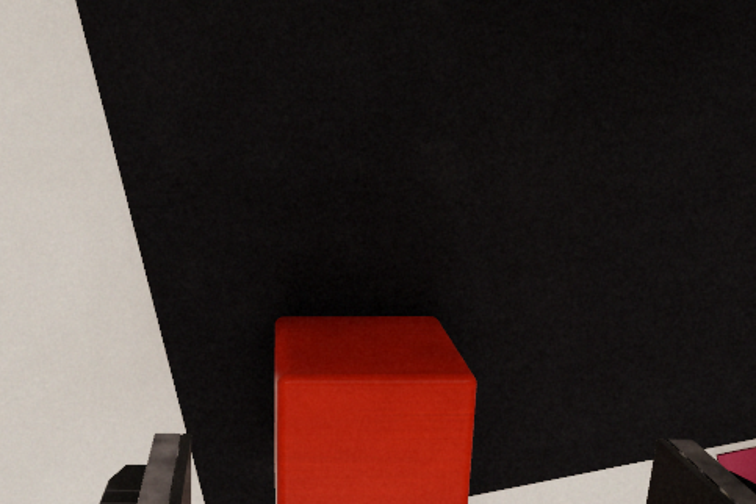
fingertips → the red cube (centimeters): 3
depth to the spot at pixel column 476, row 351 (centimeters): 25
the spot at pixel column 476, row 351 left/right from fingers (centimeters): right 4
the spot at pixel column 511, row 332 depth (centimeters): 25
lateral correction for the spot at pixel column 511, row 332: right
